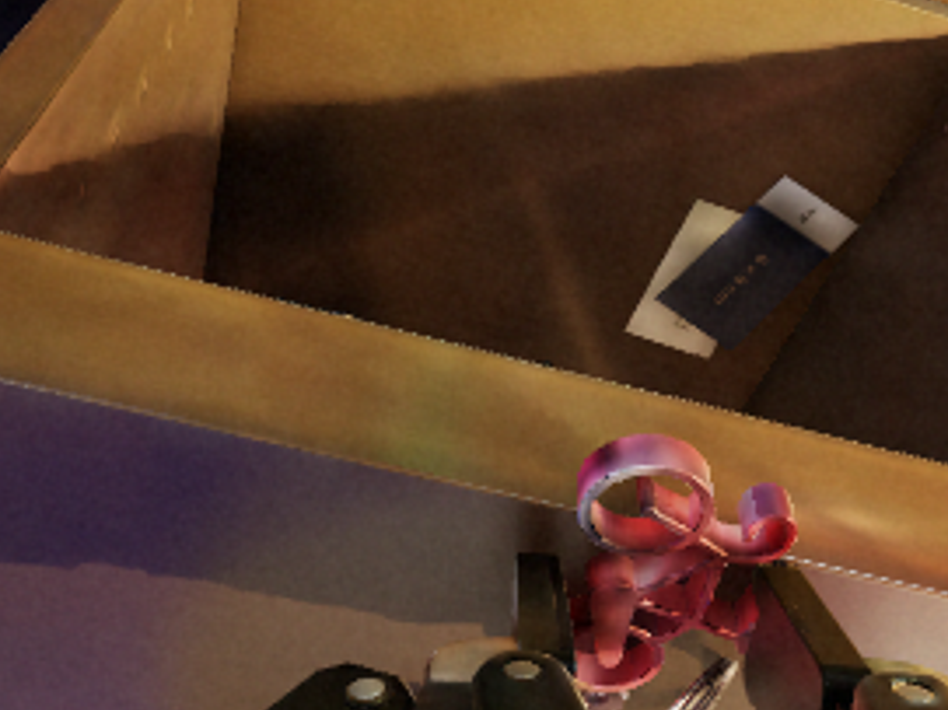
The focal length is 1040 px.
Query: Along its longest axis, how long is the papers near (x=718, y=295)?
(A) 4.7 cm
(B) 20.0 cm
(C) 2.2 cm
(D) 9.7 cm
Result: D
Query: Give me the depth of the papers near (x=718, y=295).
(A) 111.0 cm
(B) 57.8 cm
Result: B
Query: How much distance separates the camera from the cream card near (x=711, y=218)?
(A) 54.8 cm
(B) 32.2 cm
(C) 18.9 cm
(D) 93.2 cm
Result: A
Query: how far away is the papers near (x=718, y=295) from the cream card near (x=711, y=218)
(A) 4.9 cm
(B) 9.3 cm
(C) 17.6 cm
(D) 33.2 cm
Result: A
